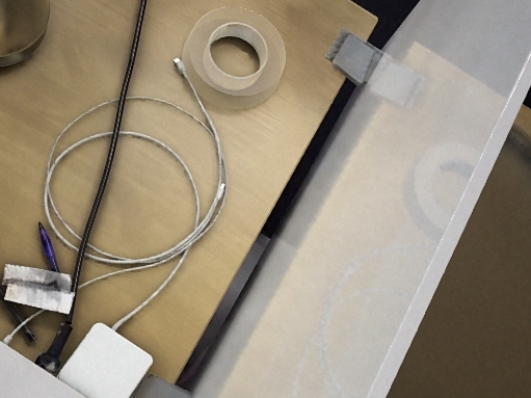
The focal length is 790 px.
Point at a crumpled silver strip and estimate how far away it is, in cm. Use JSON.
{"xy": [45, 295], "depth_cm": 89.3}
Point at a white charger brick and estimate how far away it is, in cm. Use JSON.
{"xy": [88, 368], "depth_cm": 87.2}
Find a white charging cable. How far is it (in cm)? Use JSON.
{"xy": [178, 62], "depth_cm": 102.3}
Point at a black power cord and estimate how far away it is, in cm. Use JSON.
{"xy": [96, 203], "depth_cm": 94.4}
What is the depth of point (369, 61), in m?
1.085
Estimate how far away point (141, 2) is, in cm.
102.2
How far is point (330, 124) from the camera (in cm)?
200.4
